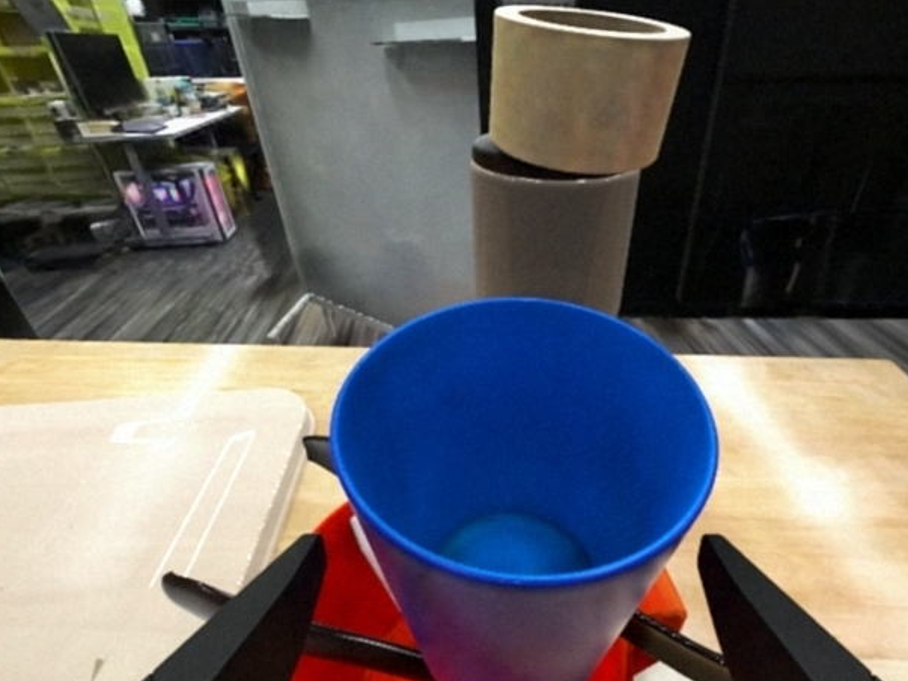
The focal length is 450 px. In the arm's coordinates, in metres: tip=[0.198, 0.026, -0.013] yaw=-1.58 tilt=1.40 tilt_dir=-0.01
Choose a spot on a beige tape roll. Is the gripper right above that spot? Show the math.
Beige tape roll: pixel (619, 95)
Spot straight below the gripper: (510, 659)
Offset right in the image ~ 0.032 m
Offset up in the image ~ 0.089 m
Image right, in the arm's axes = (cos(yaw), sin(yaw)) = (cos(-1.58), sin(-1.58)) = (-0.009, -1.000)
Image up, in the arm's axes = (-sin(yaw), cos(yaw)) = (1.000, -0.009)
Move = offset right * image right + offset up * image up = 0.032 * (-0.009, -1.000) + 0.089 * (1.000, -0.009) = (0.089, -0.033) m
Target = tip + move = (0.198, 0.026) + (0.089, -0.033) = (0.287, -0.007) m
Length of the move = sqrt(0.089**2 + (-0.033)**2) = 0.095 m
Lined up (within 0.02 m)? 0.095 >= 0.02, so no
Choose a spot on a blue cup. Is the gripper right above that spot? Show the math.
Blue cup: pixel (574, 469)
Spot straight below the gripper: (510, 659)
Offset right in the image ~ 0.022 m
Offset up in the image ~ 0.043 m
Image right, in the arm's axes = (cos(yaw), sin(yaw)) = (cos(-1.58), sin(-1.58)) = (-0.009, -1.000)
Image up, in the arm's axes = (-sin(yaw), cos(yaw)) = (1.000, -0.009)
Move = offset right * image right + offset up * image up = 0.022 * (-0.009, -1.000) + 0.043 * (1.000, -0.009) = (0.043, -0.022) m
Target = tip + move = (0.198, 0.026) + (0.043, -0.022) = (0.241, 0.004) m
Length of the move = sqrt(0.043**2 + (-0.022)**2) = 0.048 m
Lined up (within 0.02 m)? 0.048 >= 0.02, so no
